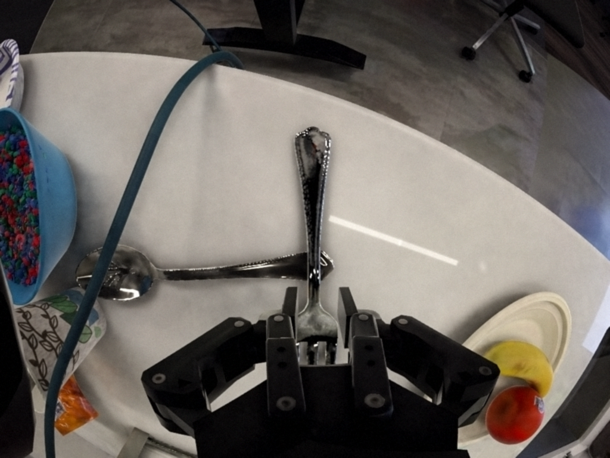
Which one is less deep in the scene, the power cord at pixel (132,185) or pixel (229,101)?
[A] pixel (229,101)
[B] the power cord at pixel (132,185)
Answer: B
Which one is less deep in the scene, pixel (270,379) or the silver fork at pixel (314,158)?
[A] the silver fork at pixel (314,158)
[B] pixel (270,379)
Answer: B
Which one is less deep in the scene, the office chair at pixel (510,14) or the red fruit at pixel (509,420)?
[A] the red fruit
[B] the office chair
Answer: A
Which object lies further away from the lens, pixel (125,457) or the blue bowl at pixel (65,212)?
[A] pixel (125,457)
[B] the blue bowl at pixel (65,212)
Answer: A
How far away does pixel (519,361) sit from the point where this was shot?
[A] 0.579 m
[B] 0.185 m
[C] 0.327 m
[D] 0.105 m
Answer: B
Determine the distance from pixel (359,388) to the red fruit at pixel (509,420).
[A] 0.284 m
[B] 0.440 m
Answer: A
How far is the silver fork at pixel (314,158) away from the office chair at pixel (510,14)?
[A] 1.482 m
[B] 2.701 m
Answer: A
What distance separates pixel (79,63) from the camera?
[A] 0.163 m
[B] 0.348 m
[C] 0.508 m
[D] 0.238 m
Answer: A
